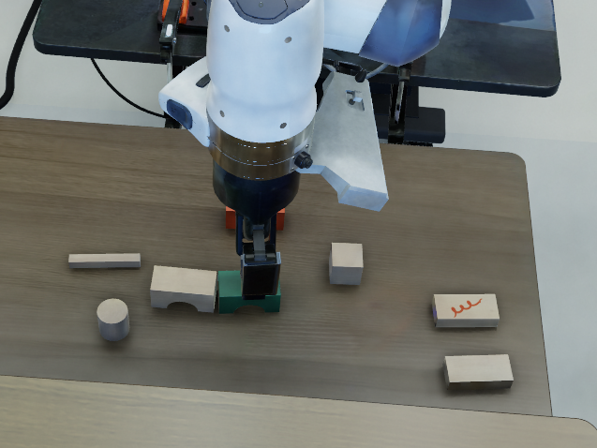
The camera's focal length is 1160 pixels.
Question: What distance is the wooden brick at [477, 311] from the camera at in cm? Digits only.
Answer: 111.9

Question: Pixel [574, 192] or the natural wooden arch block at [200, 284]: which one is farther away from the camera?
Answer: pixel [574, 192]

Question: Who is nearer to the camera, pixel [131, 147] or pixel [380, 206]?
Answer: pixel [380, 206]

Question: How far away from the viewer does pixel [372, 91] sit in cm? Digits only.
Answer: 213.7

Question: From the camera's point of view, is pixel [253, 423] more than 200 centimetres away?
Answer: no

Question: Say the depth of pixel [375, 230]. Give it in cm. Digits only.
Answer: 119.2

